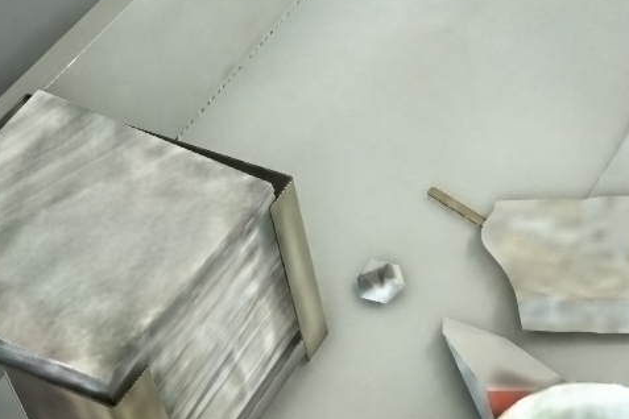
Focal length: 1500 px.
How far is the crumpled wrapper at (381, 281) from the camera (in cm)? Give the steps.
Actual size: about 2.5 cm
Endpoints: (358, 276), (403, 287)
Size in the image = sqrt((403 - 358)^2 + (287 - 276)^2) = 46 px
Depth = focal length * actual size / size in the image = 1500 * 2.5 / 46 = 81.5 cm
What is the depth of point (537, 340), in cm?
75.9
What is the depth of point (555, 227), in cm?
80.4
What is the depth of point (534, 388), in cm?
72.9
